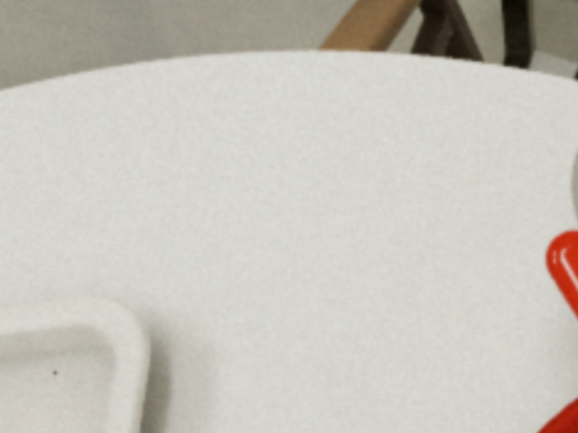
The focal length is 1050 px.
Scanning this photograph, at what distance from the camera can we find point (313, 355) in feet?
1.31

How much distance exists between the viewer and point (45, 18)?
1.39 meters

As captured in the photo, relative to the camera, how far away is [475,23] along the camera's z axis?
118.8 cm

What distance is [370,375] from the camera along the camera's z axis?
0.39 meters

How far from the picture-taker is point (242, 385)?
402 mm

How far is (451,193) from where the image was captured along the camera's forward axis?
0.43 metres

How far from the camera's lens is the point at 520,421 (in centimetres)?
35.6

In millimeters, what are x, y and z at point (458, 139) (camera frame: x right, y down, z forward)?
(72, -33, 446)

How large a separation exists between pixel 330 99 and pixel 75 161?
0.12 m

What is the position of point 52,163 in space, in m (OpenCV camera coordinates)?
(-0.105, -0.023, 0.508)

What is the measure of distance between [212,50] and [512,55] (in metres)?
0.49

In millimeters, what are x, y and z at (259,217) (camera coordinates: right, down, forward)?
(-12, 1, 451)

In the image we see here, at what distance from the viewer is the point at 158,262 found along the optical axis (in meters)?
0.45

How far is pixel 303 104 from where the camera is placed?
0.48 m
